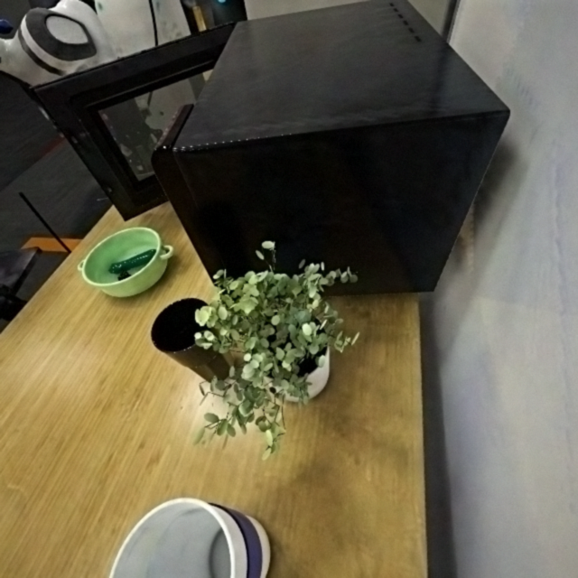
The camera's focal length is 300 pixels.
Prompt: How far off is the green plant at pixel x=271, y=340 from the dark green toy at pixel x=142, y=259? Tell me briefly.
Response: Estimated: 0.387 m.

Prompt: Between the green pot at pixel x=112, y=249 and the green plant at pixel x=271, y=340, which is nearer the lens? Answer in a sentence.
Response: The green plant is closer.

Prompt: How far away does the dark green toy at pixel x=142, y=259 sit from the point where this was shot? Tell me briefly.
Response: 0.613 m, roughly.

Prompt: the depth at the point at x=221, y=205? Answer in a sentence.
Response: The depth is 0.346 m.

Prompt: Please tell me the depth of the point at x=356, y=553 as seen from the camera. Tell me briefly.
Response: Approximately 0.312 m.

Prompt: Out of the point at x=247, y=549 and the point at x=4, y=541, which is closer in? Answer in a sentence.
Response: That's the point at x=247, y=549.

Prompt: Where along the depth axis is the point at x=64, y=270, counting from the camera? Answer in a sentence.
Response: Its depth is about 0.668 m.

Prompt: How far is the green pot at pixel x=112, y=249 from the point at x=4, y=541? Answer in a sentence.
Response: The distance is about 0.476 m.

